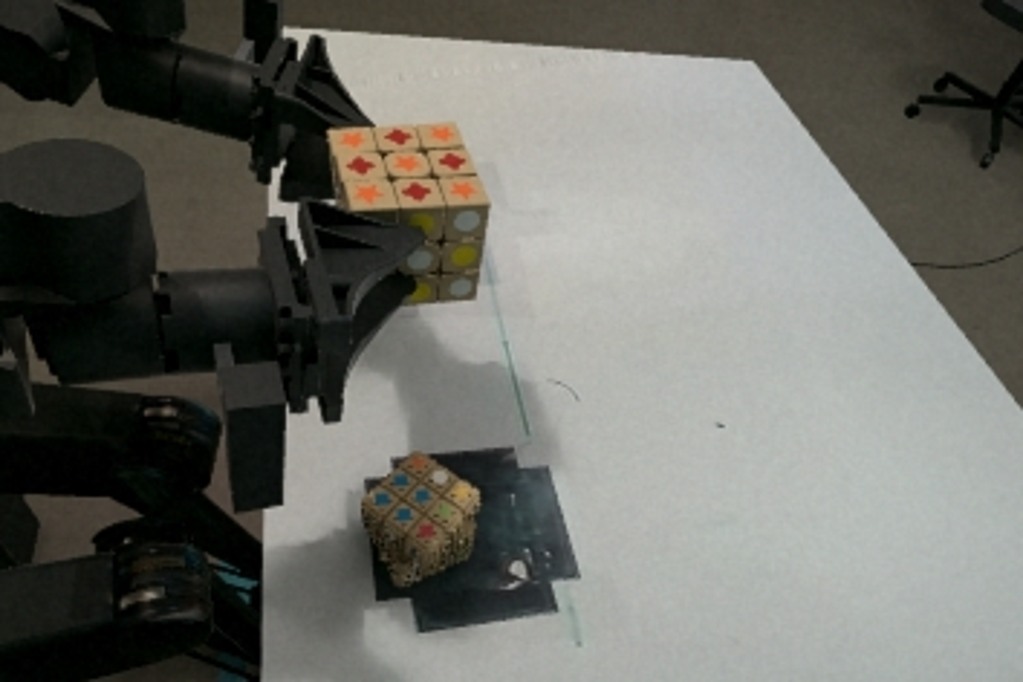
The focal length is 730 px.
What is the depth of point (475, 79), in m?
1.02
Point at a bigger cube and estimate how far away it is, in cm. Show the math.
Pixel: (400, 192)
Opposite edges: (403, 124), (423, 303)
Span in the image = sqrt((423 - 403)^2 + (303 - 124)^2) = 180 px
True span: about 12.3 cm
Depth = focal length * true span / span in the image = 730 * 12.3 / 180 = 49.9 cm
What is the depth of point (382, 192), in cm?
45.8
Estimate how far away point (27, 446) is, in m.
0.78
